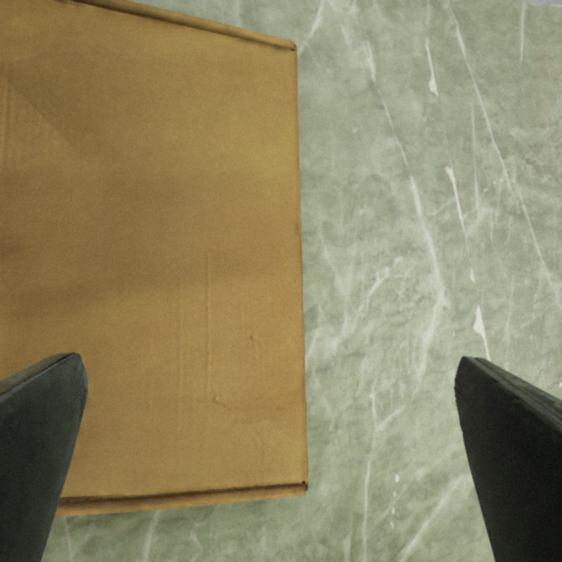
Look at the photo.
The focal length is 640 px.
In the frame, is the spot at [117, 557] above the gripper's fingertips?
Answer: Nope.
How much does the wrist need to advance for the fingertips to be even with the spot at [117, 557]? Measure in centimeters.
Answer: About 4 cm, forward only.
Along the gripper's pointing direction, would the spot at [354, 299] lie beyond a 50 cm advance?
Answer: nope
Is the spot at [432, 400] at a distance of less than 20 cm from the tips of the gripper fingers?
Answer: nope
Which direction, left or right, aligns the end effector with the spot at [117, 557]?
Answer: It's left for the spot at [117, 557].
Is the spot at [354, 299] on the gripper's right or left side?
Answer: From what I can see, right.
